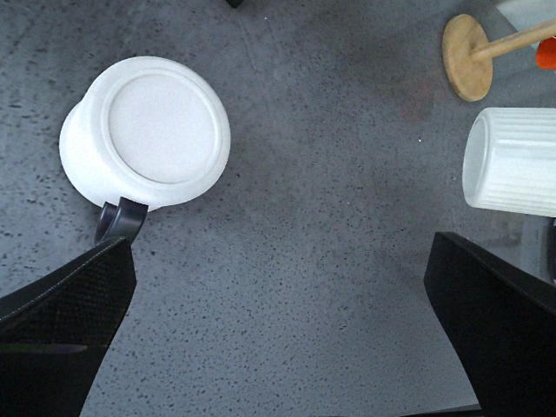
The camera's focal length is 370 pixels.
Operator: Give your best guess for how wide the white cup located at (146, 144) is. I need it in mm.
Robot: Probably around 77 mm.
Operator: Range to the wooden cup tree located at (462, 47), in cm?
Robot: 55 cm, roughly.
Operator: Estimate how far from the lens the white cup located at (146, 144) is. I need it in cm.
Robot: Around 21 cm.
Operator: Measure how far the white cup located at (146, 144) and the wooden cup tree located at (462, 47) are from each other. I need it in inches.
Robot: Roughly 21 in.
